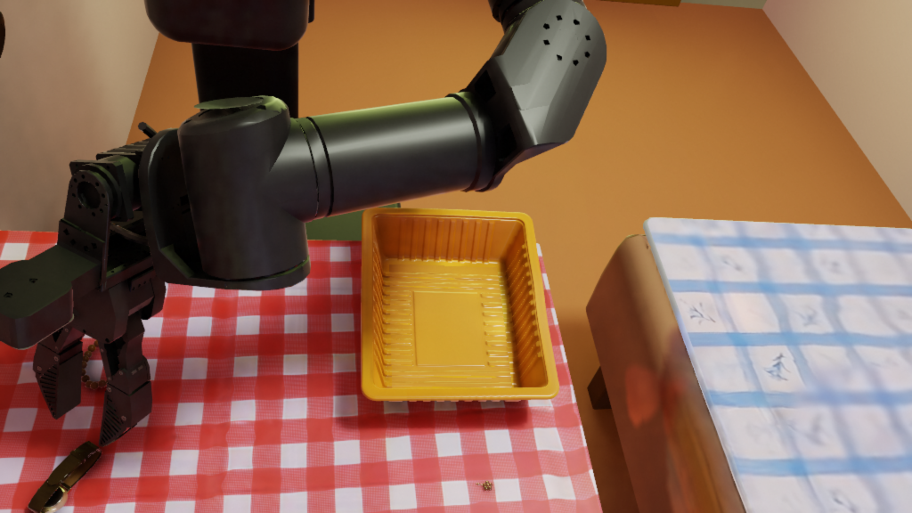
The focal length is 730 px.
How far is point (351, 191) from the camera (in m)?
0.522
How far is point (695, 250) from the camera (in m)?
1.344
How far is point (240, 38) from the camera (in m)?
0.834
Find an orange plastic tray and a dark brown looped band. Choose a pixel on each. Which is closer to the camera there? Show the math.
Orange plastic tray: pixel (423, 312), depth: about 85.8 cm
Dark brown looped band: pixel (72, 468), depth: about 66.1 cm
Depths: 66.1 < 85.8
Answer: dark brown looped band
